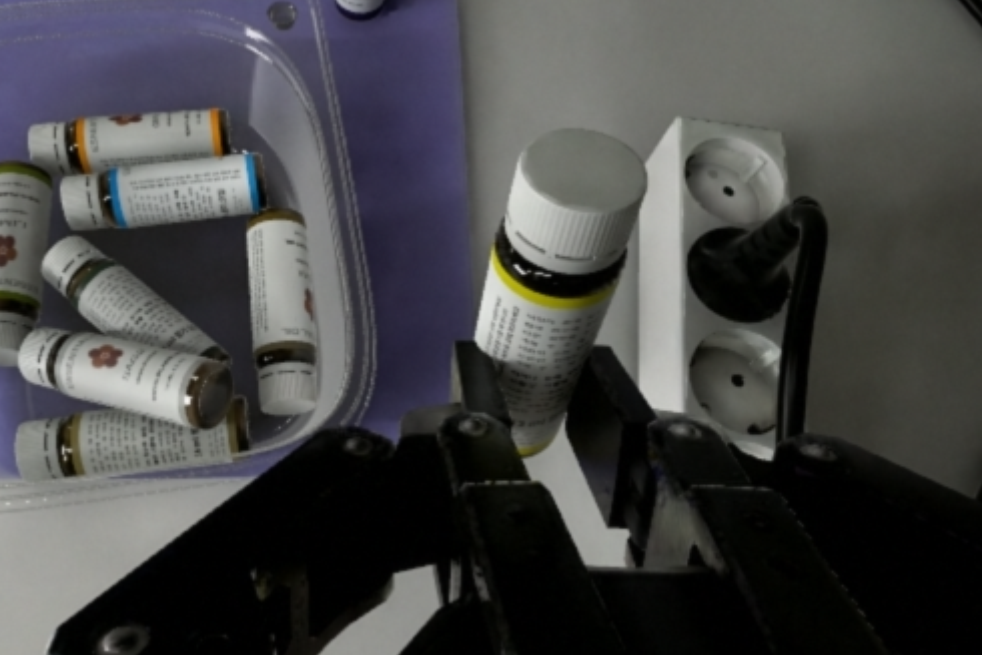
How far would my fingertips travel in a straight line to get to the black power cord at (814, 231)?
(A) 0.179 m (B) 0.042 m (C) 0.111 m (D) 0.069 m
(C)
